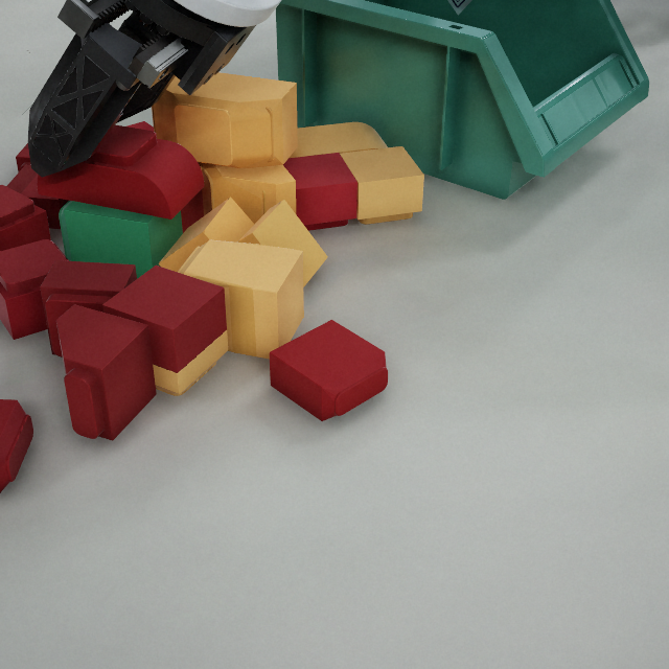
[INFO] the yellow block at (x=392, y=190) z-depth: 49 cm
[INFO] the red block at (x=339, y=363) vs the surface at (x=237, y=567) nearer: The surface at (x=237, y=567)
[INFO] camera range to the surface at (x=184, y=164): 45 cm
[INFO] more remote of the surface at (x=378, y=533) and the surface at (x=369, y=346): The surface at (x=369, y=346)
